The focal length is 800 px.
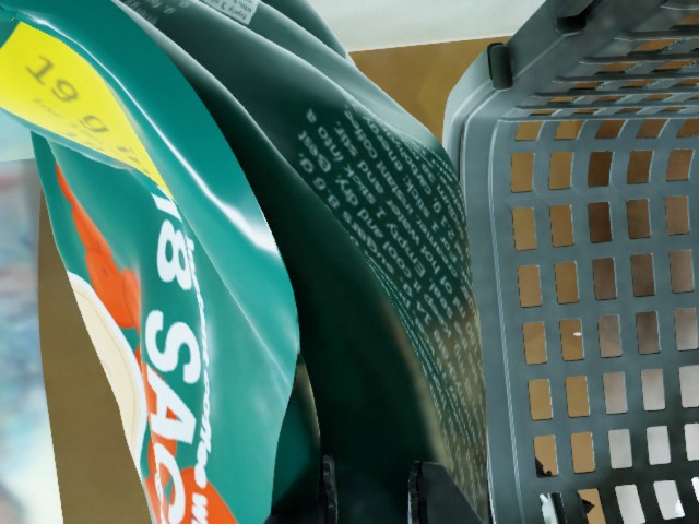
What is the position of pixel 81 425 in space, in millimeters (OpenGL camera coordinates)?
(-375, -228, -1125)

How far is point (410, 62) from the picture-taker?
3.616 ft

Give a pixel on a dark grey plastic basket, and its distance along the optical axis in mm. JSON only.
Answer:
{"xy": [524, 83], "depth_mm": 340}

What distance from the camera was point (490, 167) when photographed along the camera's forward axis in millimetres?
478

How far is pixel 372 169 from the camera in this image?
131 millimetres

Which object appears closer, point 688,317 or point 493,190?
point 493,190

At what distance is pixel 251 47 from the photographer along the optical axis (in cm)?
11.7

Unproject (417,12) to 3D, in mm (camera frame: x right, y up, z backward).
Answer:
(76, 278, -895)

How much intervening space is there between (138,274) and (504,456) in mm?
384

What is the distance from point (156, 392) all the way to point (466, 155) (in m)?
0.352

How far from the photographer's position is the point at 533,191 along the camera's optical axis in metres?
0.483

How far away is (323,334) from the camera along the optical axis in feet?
0.299

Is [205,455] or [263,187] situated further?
[205,455]

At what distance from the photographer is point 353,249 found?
0.307 feet

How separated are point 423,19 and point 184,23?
86.9 centimetres

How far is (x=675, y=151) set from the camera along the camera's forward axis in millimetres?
804

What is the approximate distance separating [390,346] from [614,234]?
419mm

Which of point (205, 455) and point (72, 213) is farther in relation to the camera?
point (72, 213)
